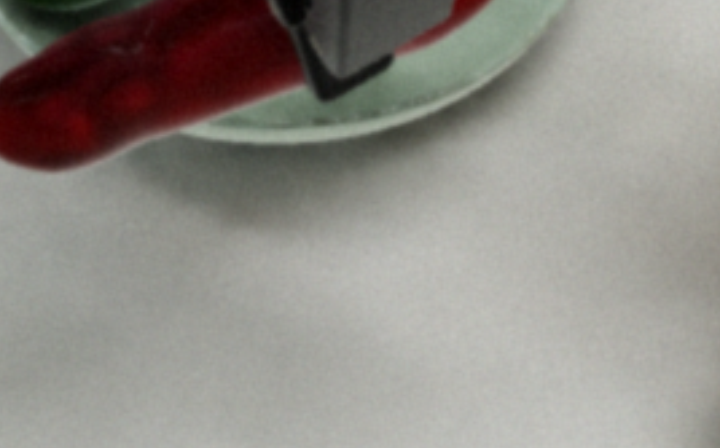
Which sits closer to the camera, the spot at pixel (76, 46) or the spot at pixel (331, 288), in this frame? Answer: It's the spot at pixel (76, 46).
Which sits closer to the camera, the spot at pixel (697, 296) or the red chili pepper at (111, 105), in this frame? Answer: It's the red chili pepper at (111, 105).
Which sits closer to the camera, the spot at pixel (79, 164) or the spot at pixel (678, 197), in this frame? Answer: It's the spot at pixel (79, 164).
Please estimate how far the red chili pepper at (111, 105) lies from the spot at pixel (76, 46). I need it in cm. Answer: Just about 1.6 centimeters.
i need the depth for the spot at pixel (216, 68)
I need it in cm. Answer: 30.9 centimeters, roughly.
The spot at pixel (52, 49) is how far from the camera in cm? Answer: Close to 31.0 centimeters.
